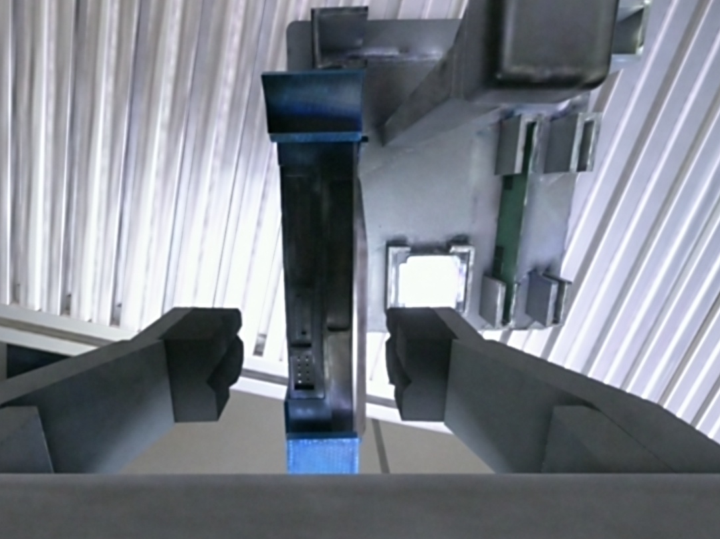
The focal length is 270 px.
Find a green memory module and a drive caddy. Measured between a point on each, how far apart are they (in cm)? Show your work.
Green memory module: at (508, 211), depth ≈ 19.2 cm
Drive caddy: at (322, 379), depth ≈ 6.5 cm
Difference across the image ≈ 13.9 cm
Depth difference = 19.2 - 6.5 = 12.7 cm
Distance = sqrt(difference across the image^2 + depth difference^2) = sqrt(13.9^2 + 12.7^2) = 18.8 cm
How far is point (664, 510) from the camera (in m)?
0.016
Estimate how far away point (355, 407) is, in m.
0.067
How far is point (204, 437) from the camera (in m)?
1.225
